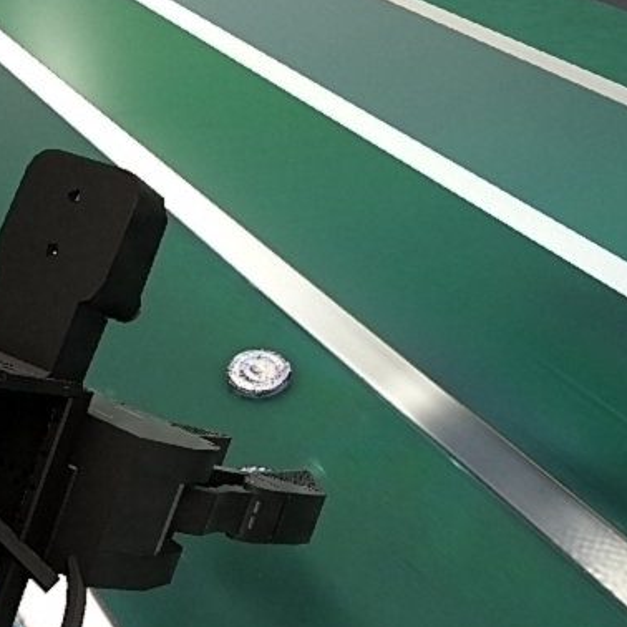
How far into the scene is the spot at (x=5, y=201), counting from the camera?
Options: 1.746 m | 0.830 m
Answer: 0.830 m
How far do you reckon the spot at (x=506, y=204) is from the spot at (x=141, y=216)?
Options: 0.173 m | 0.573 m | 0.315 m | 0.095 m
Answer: 0.573 m
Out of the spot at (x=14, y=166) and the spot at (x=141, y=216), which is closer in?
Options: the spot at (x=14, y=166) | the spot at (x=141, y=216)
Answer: the spot at (x=141, y=216)
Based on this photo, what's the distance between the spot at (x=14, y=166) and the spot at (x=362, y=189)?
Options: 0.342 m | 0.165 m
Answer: 0.342 m
